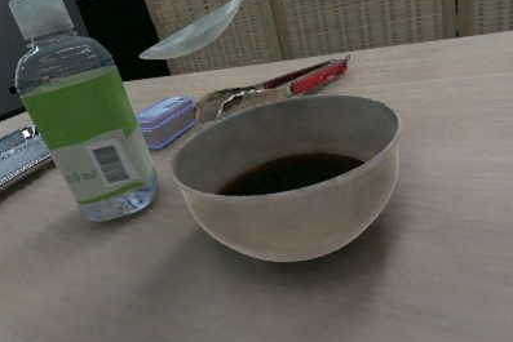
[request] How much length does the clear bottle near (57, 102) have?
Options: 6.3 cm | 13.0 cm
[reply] 13.0 cm
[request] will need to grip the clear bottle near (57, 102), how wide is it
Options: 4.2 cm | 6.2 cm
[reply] 6.2 cm
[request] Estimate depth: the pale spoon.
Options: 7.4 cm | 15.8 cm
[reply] 15.8 cm
